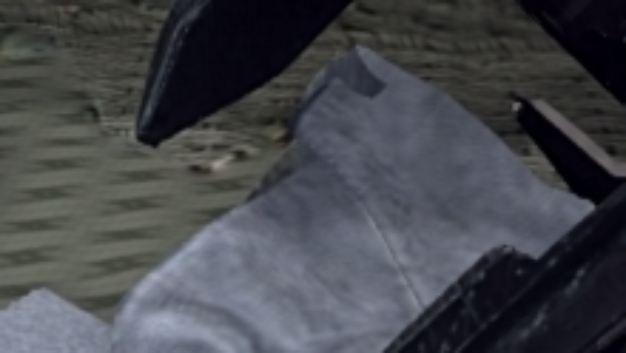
What is the depth value of the spot at pixel (x=445, y=15) (cm)?
Answer: 27.5
What is the depth value of the spot at pixel (x=394, y=331) (cm)?
Answer: 16.5
What is the depth value of the spot at pixel (x=248, y=12) (cm)?
Answer: 15.9
What is the depth value of the spot at pixel (x=385, y=1) (cm)?
Answer: 27.0
What is the depth value of the spot at pixel (x=616, y=343) (cm)?
Answer: 10.5
What is the depth value of the spot at pixel (x=308, y=149) (cm)?
Answer: 18.7
What's the camera depth reading for the spot at pixel (x=254, y=175) (cm)?
Answer: 23.7
What is the distance between the spot at pixel (x=308, y=149) and the spot at pixel (x=248, y=12), measured point to point (cm)?
Answer: 4.0
